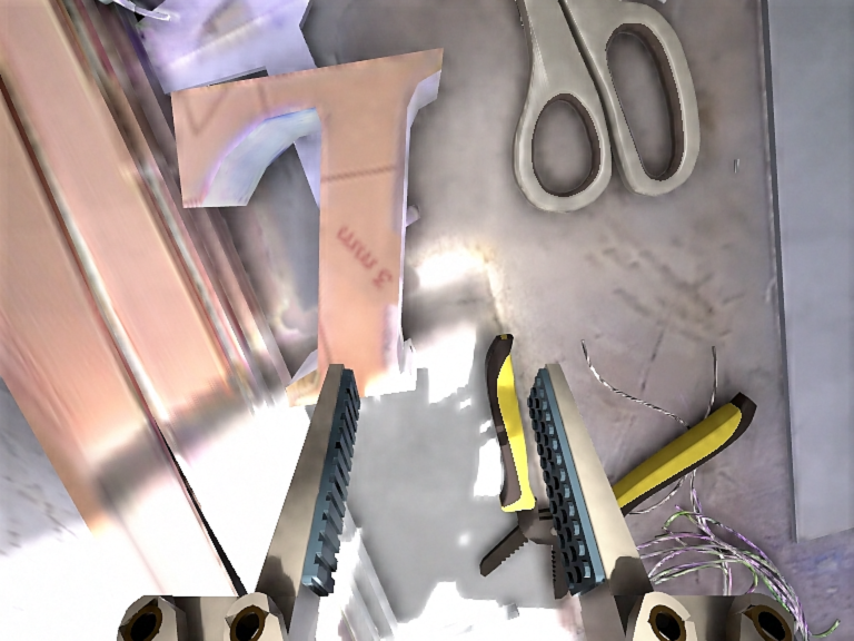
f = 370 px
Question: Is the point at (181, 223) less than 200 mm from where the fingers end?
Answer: Yes.

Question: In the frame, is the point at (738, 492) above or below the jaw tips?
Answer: Below.

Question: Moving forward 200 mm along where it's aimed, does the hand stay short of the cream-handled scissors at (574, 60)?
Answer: No.

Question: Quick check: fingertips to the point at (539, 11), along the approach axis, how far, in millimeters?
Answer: 112 mm.

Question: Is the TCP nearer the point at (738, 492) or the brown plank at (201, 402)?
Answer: The brown plank at (201, 402).

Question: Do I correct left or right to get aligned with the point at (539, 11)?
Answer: Right.

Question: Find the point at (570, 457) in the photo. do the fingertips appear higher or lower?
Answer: Higher.

